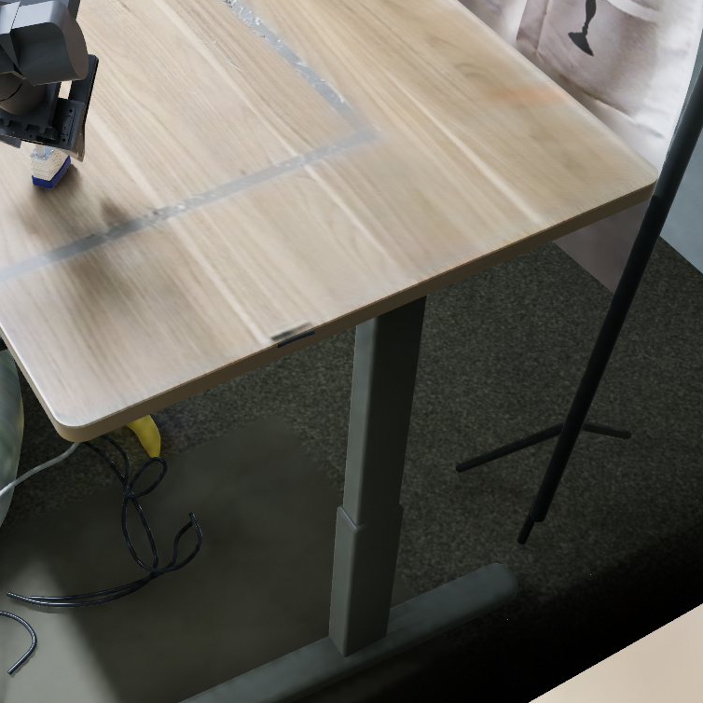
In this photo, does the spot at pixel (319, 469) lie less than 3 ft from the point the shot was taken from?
nope
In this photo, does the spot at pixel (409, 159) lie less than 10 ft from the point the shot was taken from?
yep
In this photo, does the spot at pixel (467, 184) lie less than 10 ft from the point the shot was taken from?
yep
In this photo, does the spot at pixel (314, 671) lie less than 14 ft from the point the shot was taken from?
yep
